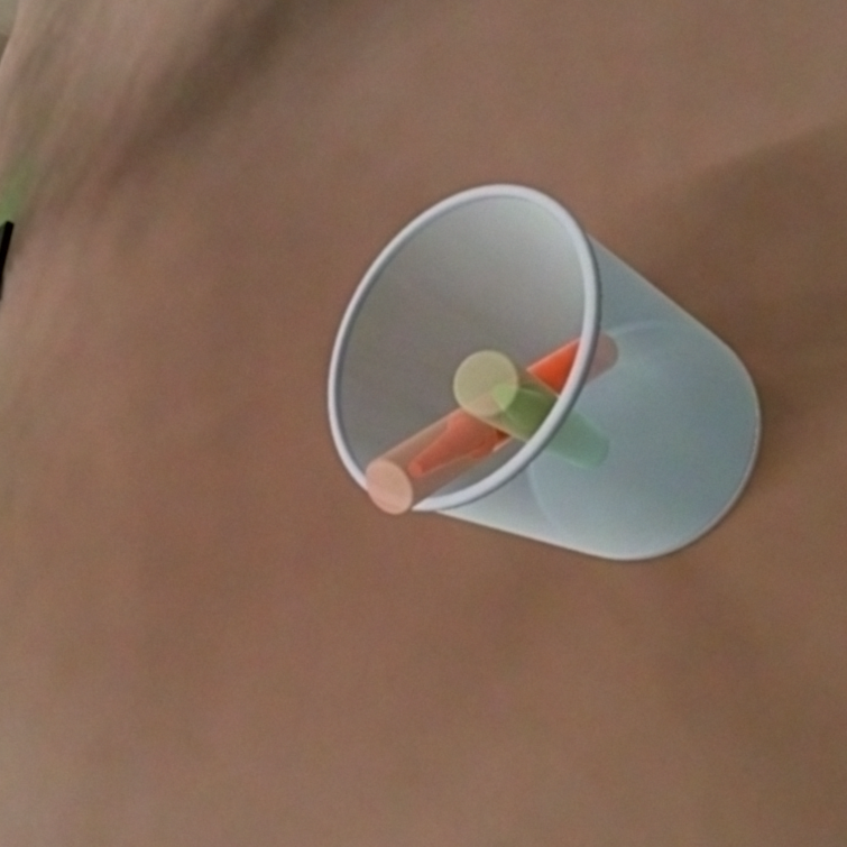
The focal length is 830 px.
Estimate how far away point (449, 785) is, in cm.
29.6
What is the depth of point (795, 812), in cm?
21.5
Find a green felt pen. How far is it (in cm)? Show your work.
Location: (518, 414)
Edge pixels: (483, 421), (521, 365)
Apparent size = √((521 - 483)² + (421 - 365)²) = 68 px
Actual size ≈ 1.4 cm
Distance = focal length · actual size / apparent size = 830 · 1.4 / 68 = 17.1 cm
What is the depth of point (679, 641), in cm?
25.0
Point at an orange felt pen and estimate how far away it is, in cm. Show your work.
Location: (414, 470)
Edge pixels: (418, 433), (451, 481)
Apparent size = √((451 - 418)² + (481 - 433)²) = 58 px
Actual size ≈ 1.5 cm
Distance = focal length · actual size / apparent size = 830 · 1.5 / 58 = 21.5 cm
